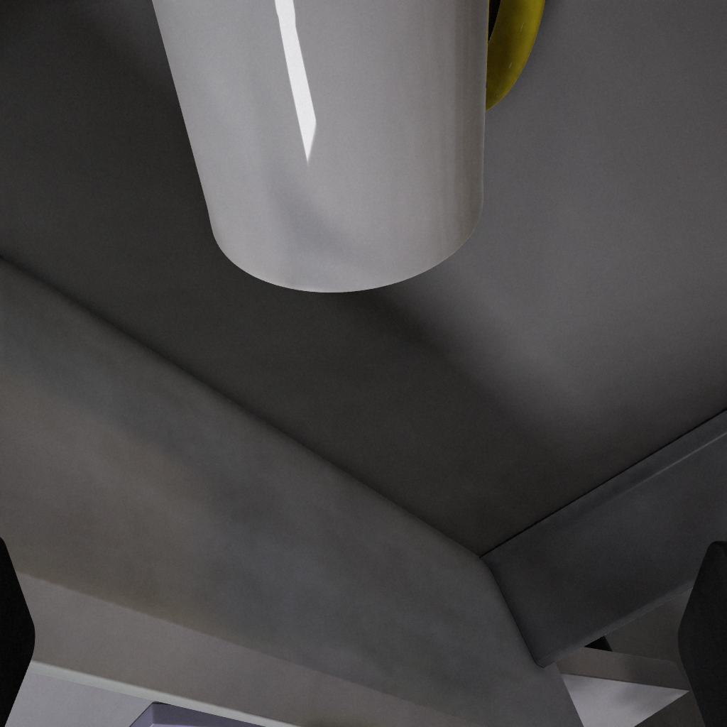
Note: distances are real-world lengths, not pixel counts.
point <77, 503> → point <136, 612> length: 4 cm.
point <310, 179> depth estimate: 18 cm.
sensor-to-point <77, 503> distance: 22 cm.
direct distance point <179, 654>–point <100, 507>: 5 cm.
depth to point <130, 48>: 23 cm.
